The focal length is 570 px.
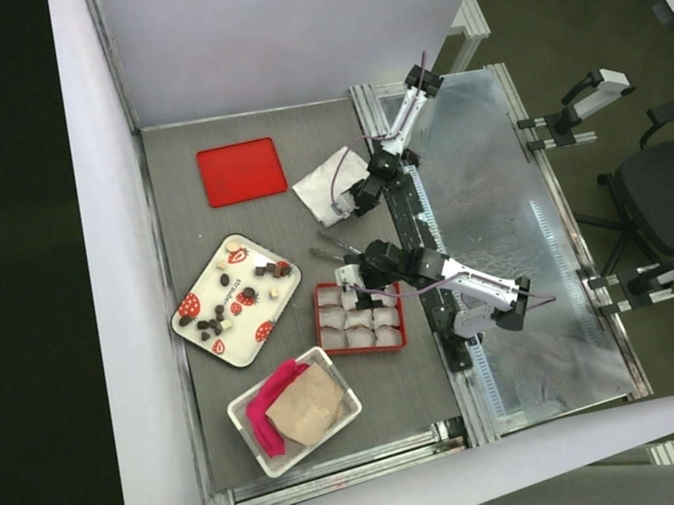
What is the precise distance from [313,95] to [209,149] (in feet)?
1.385

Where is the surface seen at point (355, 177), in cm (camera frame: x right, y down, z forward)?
(6.0, -24.3, 184.1)

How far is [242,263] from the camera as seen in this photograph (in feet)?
5.530

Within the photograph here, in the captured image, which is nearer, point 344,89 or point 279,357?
point 279,357

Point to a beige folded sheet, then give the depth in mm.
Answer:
(313, 390), 1501 mm

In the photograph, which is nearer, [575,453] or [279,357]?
[575,453]

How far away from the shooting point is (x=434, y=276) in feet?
4.087

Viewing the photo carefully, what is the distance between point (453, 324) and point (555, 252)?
1.760 ft

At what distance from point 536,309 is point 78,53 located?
1.425m

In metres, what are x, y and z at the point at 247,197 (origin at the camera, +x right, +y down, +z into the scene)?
(-0.279, -0.170, 1.768)

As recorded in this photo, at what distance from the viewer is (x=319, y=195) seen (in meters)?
1.799

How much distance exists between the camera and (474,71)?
2.079m

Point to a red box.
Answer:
(396,306)

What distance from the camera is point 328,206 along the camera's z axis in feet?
5.874

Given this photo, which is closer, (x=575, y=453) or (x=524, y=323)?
(x=575, y=453)

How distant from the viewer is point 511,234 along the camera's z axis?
185.3 centimetres

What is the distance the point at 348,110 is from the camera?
6.364ft

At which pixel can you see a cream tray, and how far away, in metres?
[253,337], 1.612 metres

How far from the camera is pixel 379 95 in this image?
197.7 cm

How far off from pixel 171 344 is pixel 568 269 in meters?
1.255
